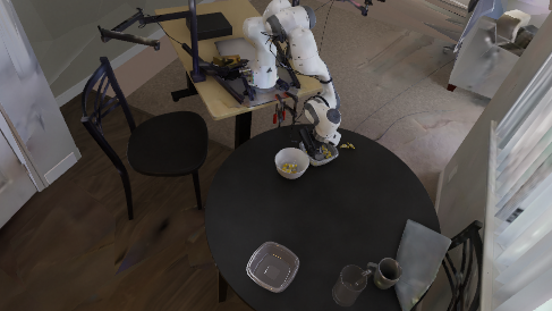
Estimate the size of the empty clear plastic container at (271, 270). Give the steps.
True size ≈ 18.0 cm
Edges: (251, 255), (294, 277)
Size in the image = √((294 − 251)² + (277 − 255)²) = 48 px
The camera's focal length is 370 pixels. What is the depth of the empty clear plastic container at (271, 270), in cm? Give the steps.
Depth = focal length × true size / size in the image = 370 × 18.0 / 48 = 138.8 cm
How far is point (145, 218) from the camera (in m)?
2.303
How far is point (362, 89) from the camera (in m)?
3.544
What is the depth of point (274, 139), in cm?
191.0
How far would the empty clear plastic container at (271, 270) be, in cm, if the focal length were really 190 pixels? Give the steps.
Depth = focal length × true size / size in the image = 190 × 18.0 / 48 = 71.2 cm
